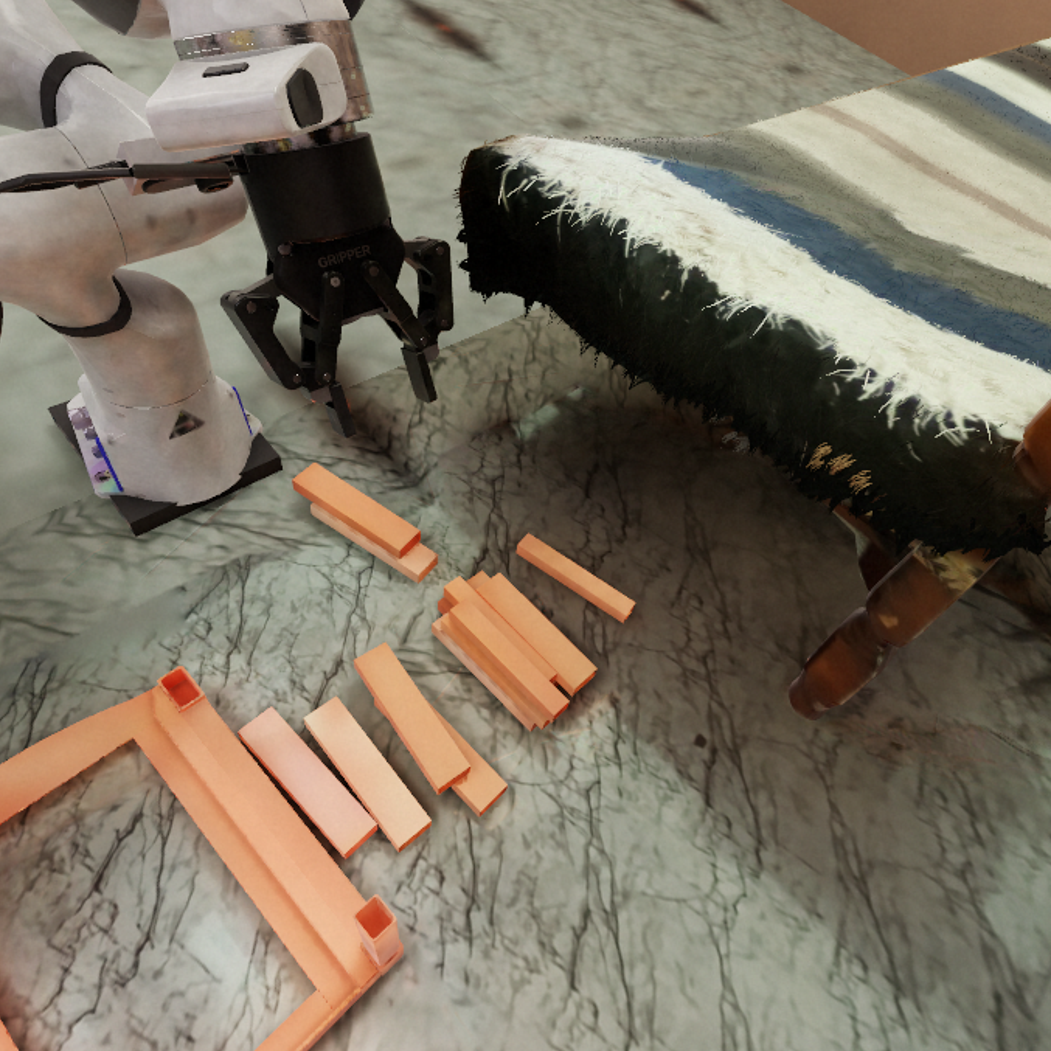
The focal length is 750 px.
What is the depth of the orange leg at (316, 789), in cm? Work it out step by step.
Actual size ≈ 16.0 cm
Edges: (254, 718), (363, 843)
Size in pixels = √((363 - 254)² + (843 - 718)²) = 166 px
Distance = focal length · actual size / size in pixels = 750 · 16.0 / 166 = 72.3 cm
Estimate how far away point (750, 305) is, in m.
0.618
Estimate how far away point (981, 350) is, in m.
0.650
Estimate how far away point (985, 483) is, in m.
0.540
